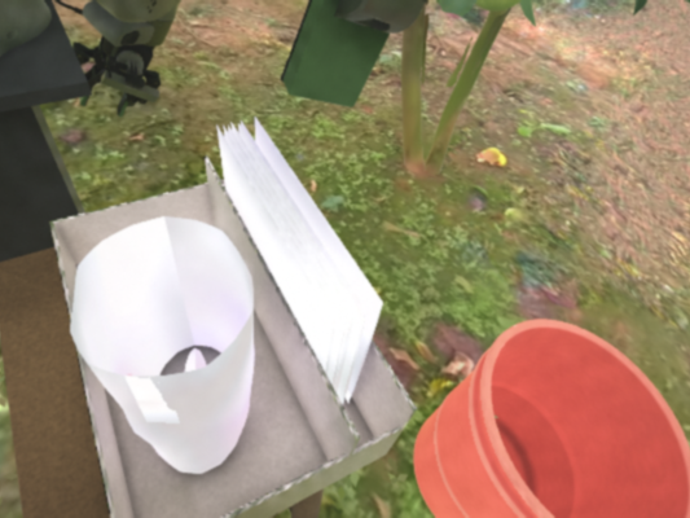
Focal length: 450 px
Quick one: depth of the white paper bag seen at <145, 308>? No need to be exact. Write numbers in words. Thirty centimetres.
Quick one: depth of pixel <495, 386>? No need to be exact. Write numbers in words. Seventy-five centimetres.
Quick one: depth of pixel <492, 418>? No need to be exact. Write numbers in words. Fifty-one centimetres.
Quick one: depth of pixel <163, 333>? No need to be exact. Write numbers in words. Thirty-three centimetres.
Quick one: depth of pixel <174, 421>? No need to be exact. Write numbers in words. Twenty-three centimetres.
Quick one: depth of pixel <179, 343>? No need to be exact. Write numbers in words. Thirty-five centimetres.
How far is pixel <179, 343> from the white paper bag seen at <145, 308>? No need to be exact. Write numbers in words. Seven centimetres.
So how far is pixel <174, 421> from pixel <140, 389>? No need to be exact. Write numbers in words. Four centimetres.
